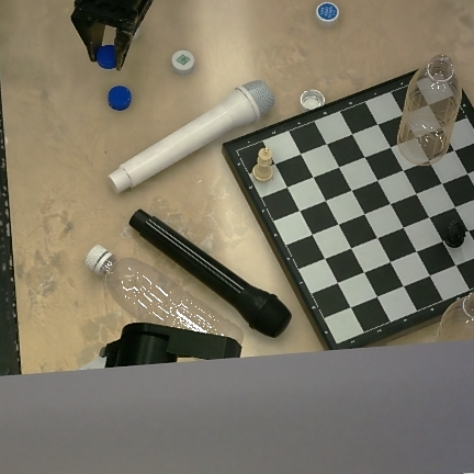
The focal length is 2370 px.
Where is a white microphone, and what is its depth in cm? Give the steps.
Location: (179, 145)
Edges: (107, 178), (271, 91)
Size in pixels = √((271 - 107)² + (178 - 91)²) = 186 px
Actual size ≈ 23.3 cm
Distance from the camera = focal length × actual size / size in pixels = 2370 × 23.3 / 186 = 296.9 cm
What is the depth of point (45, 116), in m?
2.97
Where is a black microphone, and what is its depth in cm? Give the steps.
Location: (251, 301)
Edges: (128, 223), (287, 327)
Size in pixels = √((287 - 128)² + (327 - 223)²) = 190 px
Actual size ≈ 23.8 cm
Distance from the camera = focal length × actual size / size in pixels = 2370 × 23.8 / 190 = 296.9 cm
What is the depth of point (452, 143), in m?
2.94
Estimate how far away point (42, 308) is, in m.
2.85
